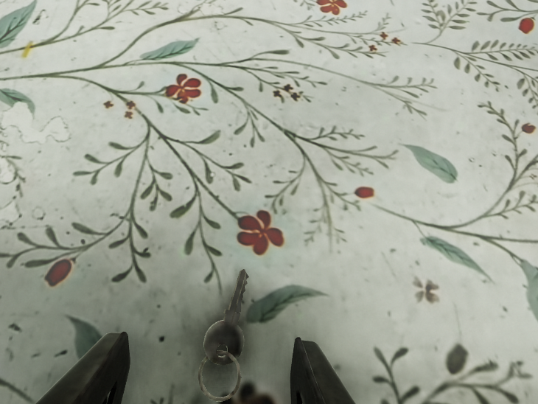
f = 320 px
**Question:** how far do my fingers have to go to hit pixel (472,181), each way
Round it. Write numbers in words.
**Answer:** Right: four inches; up: one inch; forward: three inches.

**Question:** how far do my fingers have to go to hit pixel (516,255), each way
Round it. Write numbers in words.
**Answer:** Right: five inches; up: zero inches; forward: two inches.

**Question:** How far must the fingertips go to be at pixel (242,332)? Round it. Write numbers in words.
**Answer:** One inch.

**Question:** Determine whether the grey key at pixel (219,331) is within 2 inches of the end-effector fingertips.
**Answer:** Yes.

